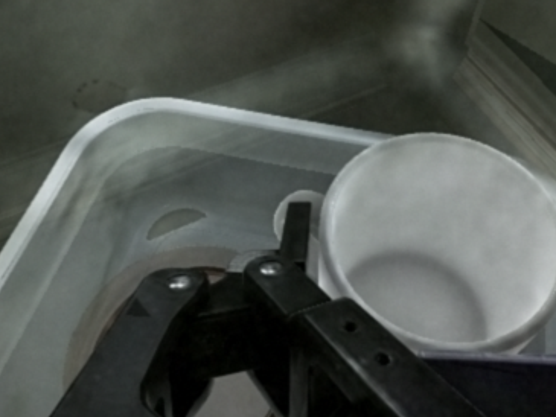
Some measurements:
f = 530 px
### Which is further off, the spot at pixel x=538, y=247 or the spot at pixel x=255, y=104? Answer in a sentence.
Of the spot at pixel x=538, y=247 and the spot at pixel x=255, y=104, the one with the larger depth is the spot at pixel x=255, y=104.

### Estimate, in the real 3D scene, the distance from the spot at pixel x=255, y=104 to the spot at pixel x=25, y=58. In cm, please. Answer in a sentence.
A string stretched from the spot at pixel x=255, y=104 to the spot at pixel x=25, y=58 would measure 10.8 cm.

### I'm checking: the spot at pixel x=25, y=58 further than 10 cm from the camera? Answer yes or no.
Yes

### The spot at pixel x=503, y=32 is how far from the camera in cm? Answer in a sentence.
Relative to the camera, the spot at pixel x=503, y=32 sits at a depth of 23.8 cm.

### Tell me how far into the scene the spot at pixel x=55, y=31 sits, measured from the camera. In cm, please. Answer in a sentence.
The spot at pixel x=55, y=31 appears at a camera distance of 20.7 cm.

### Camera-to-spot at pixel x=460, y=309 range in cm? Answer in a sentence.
The spot at pixel x=460, y=309 has a depth from the camera of 21.6 cm.

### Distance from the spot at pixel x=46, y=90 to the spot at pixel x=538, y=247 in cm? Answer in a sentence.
Measured in 3D, the distance from the spot at pixel x=538, y=247 to the spot at pixel x=46, y=90 is 19.8 cm.

